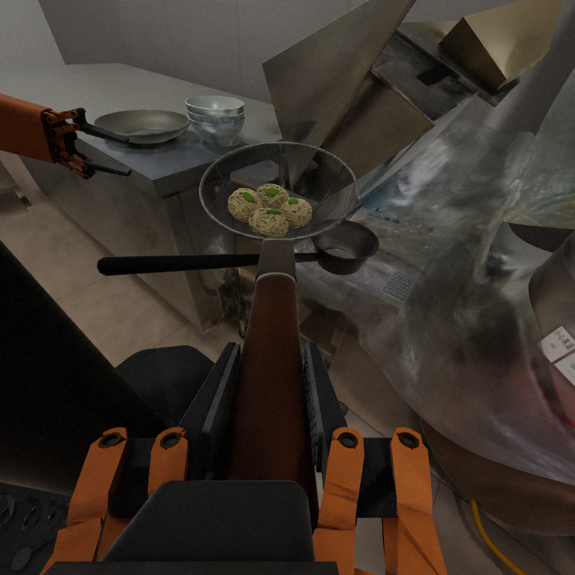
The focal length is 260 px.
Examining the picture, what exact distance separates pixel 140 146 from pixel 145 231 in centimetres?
26.0

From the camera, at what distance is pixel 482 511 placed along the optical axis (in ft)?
2.769

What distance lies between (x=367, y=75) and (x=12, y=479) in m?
0.713

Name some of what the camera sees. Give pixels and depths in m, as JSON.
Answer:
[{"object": "long handled ladle", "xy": [351, 231], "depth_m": 0.647}, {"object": "white bowl", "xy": [207, 109], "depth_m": 0.697}, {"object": "metal noodle machine", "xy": [314, 83], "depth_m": 0.484}]

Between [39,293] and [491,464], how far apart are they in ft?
3.214

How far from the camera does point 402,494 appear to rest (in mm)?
67

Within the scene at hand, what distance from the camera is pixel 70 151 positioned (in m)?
0.462

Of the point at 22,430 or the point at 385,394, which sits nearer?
the point at 22,430

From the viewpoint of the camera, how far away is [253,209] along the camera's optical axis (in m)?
0.377

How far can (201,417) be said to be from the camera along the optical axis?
0.314 feet

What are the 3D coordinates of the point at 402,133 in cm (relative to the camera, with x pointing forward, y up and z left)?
(44.6, 26.7, -19.9)

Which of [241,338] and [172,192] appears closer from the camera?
[172,192]

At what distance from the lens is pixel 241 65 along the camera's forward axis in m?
1.363

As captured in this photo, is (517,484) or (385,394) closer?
(517,484)

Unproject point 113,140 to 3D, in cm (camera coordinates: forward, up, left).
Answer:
(45.6, 26.2, 31.0)

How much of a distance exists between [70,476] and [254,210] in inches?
16.49

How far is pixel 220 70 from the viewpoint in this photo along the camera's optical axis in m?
1.463

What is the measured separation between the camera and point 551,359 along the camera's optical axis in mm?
499
